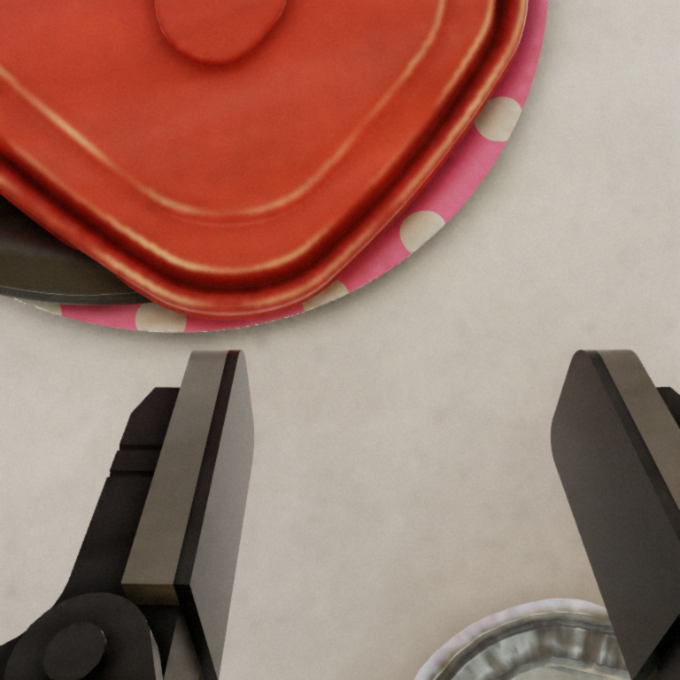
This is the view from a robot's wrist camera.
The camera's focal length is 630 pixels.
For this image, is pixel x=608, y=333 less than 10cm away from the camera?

Nope.

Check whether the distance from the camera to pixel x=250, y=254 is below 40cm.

Yep.

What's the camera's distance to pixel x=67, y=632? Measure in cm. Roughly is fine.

~5cm.

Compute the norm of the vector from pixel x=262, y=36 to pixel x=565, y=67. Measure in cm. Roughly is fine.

~11cm.

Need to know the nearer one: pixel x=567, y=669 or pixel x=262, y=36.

Pixel x=262, y=36.

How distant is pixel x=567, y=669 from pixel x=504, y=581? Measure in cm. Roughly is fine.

~3cm.

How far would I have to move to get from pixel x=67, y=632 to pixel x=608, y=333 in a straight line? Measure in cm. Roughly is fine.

~19cm.

